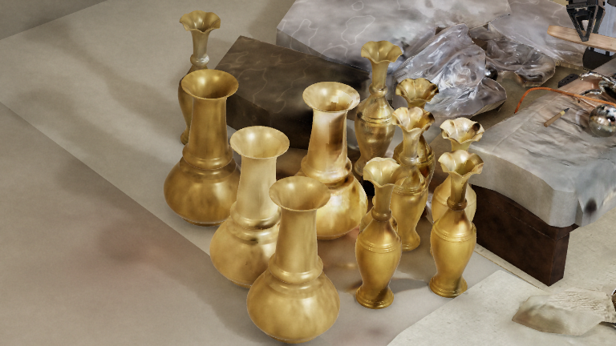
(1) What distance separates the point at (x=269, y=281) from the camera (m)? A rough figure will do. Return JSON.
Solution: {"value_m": 4.2}
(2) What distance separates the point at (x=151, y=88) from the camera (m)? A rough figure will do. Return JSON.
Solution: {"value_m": 5.0}
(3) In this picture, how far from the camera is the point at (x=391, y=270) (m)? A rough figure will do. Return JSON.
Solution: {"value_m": 4.3}
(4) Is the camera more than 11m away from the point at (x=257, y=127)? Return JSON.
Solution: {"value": false}
